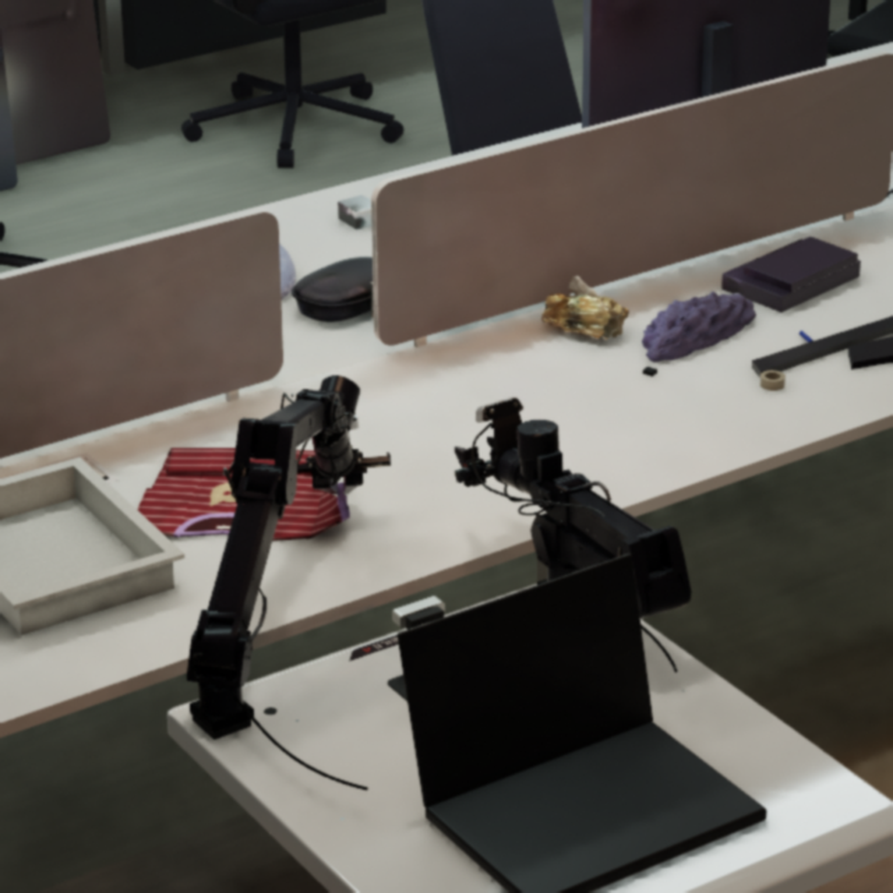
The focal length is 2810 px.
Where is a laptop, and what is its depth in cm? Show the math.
Pixel: (568, 756)
Edges: (506, 595), (623, 878)
Size in pixels = sqrt((623 - 506)**2 + (878 - 595)**2) = 306 px
Physical size ~ 41.3 cm
Depth = focal length * physical size / size in pixels = 2810 * 41.3 / 306 = 379.3 cm
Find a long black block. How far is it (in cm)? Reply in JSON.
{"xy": [811, 352], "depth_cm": 499.2}
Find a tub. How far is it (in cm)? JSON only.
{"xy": [91, 544], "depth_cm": 442.1}
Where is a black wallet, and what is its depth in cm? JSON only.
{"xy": [857, 357], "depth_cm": 497.1}
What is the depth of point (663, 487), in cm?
458.2
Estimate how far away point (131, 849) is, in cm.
497.0
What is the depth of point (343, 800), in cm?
380.3
